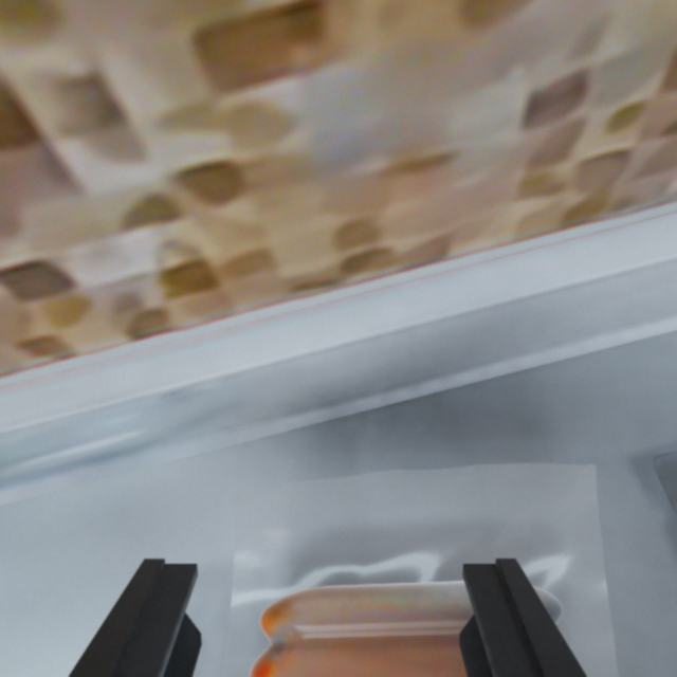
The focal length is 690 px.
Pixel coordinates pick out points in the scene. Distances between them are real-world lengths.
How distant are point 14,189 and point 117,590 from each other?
17.6 centimetres

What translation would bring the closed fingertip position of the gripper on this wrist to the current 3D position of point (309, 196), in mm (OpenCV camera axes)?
(-7, -102, 40)

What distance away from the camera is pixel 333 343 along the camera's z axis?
254 mm

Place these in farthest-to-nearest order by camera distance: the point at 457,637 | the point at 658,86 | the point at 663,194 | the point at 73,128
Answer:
the point at 663,194, the point at 457,637, the point at 658,86, the point at 73,128

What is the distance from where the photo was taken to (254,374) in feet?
0.850

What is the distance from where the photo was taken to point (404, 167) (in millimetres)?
202

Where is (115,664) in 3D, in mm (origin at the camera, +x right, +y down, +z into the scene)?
(-40, 58, 122)

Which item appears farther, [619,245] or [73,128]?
[619,245]

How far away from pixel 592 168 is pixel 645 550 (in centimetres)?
14.7

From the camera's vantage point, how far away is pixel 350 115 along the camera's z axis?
0.179 m

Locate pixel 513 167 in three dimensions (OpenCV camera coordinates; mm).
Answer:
(54, -53, 214)

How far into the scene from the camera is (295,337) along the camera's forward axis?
0.840 ft

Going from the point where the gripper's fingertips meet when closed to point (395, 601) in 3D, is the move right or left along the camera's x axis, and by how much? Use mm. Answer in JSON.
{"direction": "right", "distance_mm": 20}

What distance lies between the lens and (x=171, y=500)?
294 mm

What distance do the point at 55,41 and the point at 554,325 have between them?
211mm

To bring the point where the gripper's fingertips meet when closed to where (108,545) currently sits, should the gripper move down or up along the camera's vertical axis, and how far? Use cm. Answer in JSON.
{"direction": "down", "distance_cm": 2.7}

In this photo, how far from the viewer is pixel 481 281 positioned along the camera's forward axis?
0.257 m

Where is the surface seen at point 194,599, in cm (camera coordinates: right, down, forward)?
(-5.8, 10.4, 27.5)

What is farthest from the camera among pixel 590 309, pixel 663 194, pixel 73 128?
pixel 590 309

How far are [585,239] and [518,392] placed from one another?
0.240ft

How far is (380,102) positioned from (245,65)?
37mm

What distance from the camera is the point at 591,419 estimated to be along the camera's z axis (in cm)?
28.9

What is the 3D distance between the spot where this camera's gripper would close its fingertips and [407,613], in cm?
7.0

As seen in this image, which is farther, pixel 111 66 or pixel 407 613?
pixel 407 613

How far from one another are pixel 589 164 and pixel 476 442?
0.405 feet

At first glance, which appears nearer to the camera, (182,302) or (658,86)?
(658,86)

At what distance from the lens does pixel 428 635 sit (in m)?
0.220
